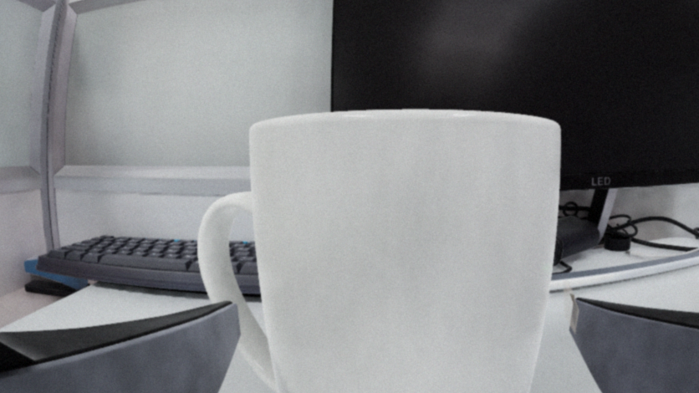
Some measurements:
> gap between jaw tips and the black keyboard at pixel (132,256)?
about 12.5 in
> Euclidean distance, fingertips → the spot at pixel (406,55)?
about 11.4 in
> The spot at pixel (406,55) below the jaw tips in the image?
no
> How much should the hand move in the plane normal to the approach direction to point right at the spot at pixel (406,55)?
right: 0.6 in, then up: 5.4 in
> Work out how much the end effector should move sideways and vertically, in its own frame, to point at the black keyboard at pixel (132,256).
left: 9.5 in, then down: 1.9 in
